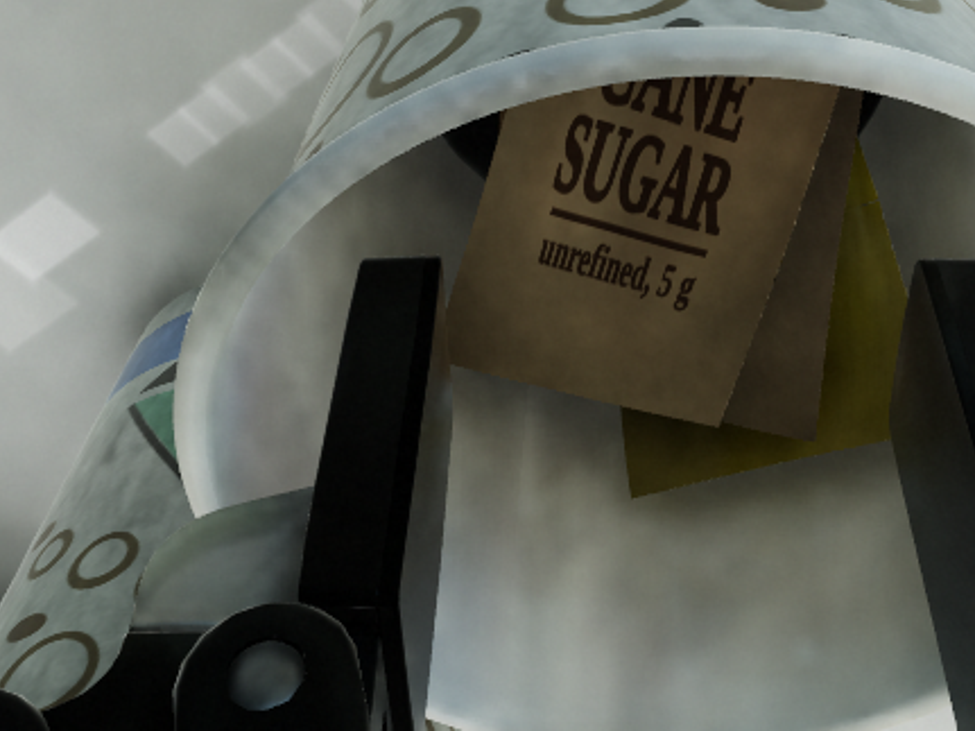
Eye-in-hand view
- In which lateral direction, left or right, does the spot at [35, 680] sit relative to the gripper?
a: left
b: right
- a: left
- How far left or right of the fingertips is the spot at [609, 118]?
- left: 0.2 in
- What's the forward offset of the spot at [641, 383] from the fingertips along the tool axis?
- 0.6 in
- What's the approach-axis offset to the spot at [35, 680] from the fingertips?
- 0.4 in
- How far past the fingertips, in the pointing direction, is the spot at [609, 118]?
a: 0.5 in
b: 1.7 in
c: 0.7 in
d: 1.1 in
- d: 1.1 in
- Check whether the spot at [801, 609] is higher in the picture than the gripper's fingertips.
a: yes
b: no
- b: no
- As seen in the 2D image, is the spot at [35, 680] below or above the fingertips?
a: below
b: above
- a: below
